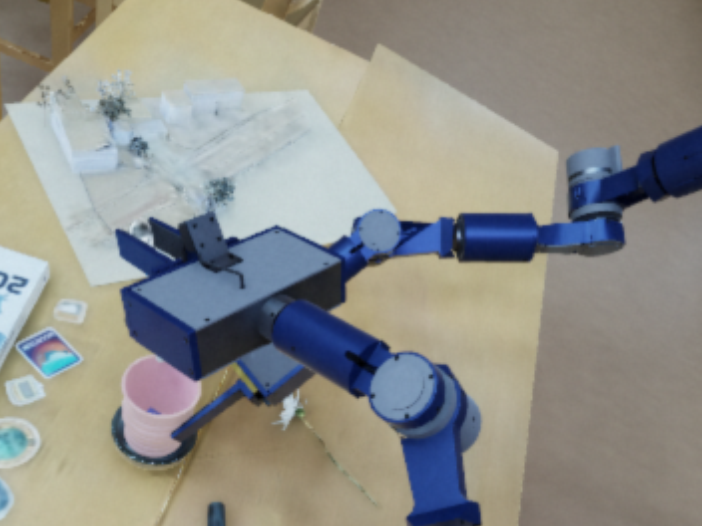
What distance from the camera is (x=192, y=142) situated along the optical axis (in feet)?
4.08

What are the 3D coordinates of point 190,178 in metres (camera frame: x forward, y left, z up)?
(1.181, 0.233, 0.118)

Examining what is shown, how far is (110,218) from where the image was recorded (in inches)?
42.55

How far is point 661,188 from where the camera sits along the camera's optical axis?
0.88m

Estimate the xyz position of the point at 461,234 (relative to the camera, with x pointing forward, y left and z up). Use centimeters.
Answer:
(89.0, -13.5, 3.0)

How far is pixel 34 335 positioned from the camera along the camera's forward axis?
0.93 meters

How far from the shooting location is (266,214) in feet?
3.90

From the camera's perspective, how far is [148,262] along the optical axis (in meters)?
0.65

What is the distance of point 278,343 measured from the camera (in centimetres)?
55.4

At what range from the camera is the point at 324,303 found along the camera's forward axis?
620mm

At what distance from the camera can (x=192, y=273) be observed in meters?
0.59
